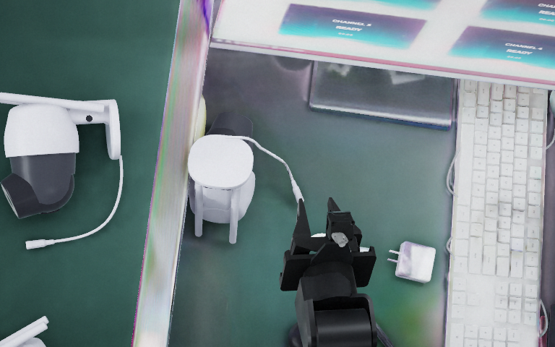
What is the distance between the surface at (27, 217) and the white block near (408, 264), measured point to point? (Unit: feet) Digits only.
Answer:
1.7
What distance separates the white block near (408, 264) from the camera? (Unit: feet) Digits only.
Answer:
5.1
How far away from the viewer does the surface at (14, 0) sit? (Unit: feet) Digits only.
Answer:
4.8
